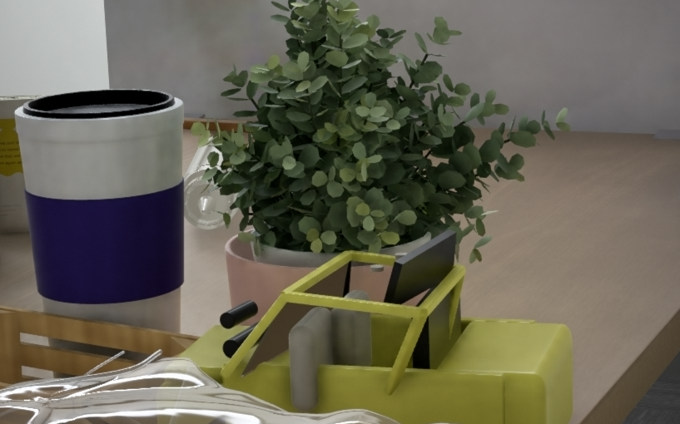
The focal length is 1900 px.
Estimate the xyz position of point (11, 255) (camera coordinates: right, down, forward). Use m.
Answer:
(-0.239, 0.032, 1.385)

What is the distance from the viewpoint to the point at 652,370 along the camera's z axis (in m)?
1.121

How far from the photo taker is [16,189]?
1.451 metres

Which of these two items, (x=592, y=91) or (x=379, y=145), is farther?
(x=592, y=91)

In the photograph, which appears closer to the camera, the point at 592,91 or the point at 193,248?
the point at 193,248

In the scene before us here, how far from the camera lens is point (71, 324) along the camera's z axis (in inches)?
40.07

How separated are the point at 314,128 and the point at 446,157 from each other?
0.333 ft

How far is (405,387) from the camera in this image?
0.845 metres

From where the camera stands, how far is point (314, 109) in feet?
3.217

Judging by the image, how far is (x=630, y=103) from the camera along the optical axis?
1771mm

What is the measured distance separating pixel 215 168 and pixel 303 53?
0.084m

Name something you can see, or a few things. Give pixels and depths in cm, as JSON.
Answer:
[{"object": "white tumbler", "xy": [87, 241], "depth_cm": 100.5}, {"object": "potted artificial plant", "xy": [347, 150], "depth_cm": 98.9}]

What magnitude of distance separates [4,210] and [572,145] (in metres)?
0.541

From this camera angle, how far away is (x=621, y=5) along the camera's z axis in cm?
175.4

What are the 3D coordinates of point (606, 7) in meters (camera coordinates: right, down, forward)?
(0.246, -0.189, 1.760)

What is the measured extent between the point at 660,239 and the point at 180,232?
453 mm

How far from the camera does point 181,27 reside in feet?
6.351

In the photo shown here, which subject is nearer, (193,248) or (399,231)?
(399,231)
